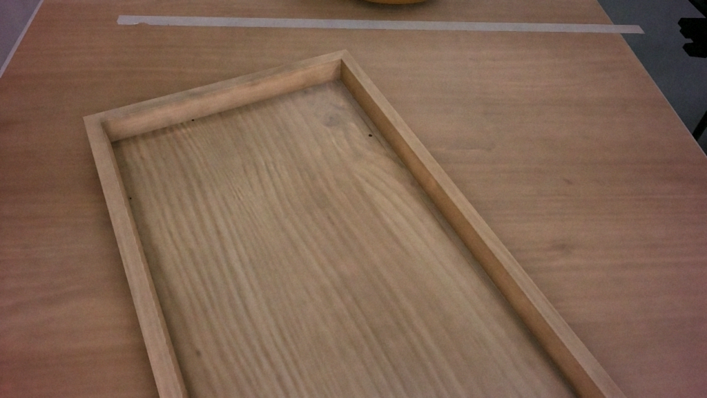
How far away from the viewer does pixel column 298, row 103 sit in inches? Roughly is fine. 12 inches
nearer the camera? pixel column 599, row 89 or pixel column 135, row 383 Pixel column 135, row 383
Please report the distance between the lens and pixel column 194, row 184. (in inches) Roughly is fine. 10 inches
Is pixel column 132, row 281 in excess of 5 inches from the lens? Yep
